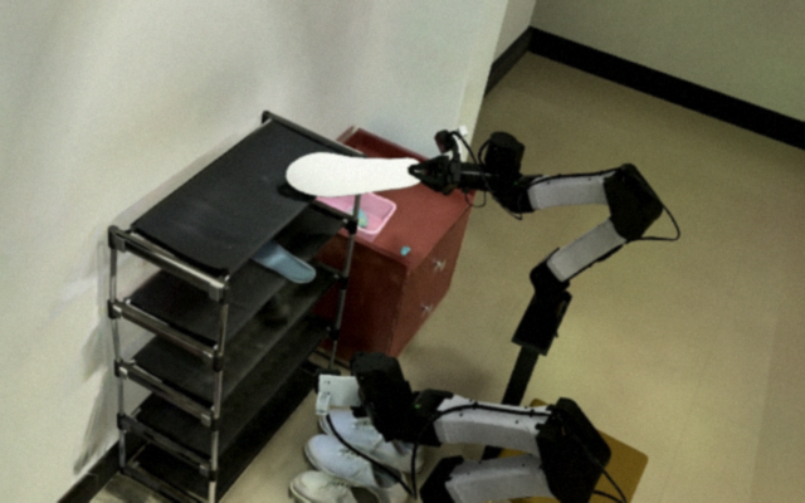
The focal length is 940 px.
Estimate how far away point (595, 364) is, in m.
2.80
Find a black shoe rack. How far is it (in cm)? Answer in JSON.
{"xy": [210, 338], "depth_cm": 185.5}
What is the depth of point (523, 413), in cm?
134.9
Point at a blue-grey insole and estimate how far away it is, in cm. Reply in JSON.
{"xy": [301, 269], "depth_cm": 203.2}
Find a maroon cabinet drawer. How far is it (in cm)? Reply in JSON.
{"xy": [430, 297], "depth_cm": 269.8}
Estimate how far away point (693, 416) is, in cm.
270.7
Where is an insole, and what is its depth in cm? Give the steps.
Location: (327, 170)
Endpoints: (285, 174), (408, 174)
Apparent span = 408 − 285 = 123 px
Real span ≈ 25.1 cm
Distance from the camera = focal length × real span ÷ apparent span = 940 × 25.1 ÷ 123 = 191.8 cm
